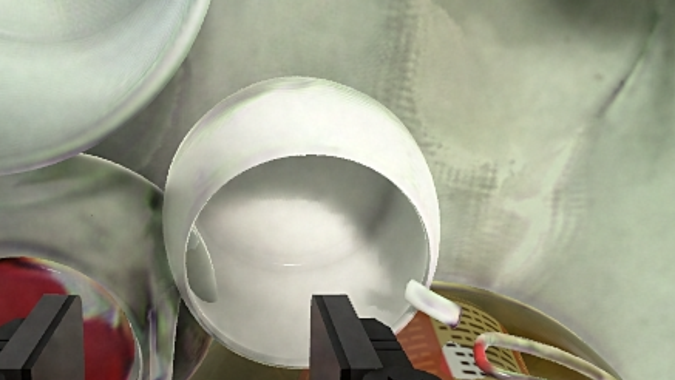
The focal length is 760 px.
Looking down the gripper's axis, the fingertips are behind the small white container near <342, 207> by 19 centimetres.
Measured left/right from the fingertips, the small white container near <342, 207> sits 6 centimetres right.
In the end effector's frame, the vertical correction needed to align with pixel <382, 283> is 4 centimetres down.
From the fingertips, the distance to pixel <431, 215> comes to 14 centimetres.
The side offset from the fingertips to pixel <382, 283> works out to 7 centimetres right.
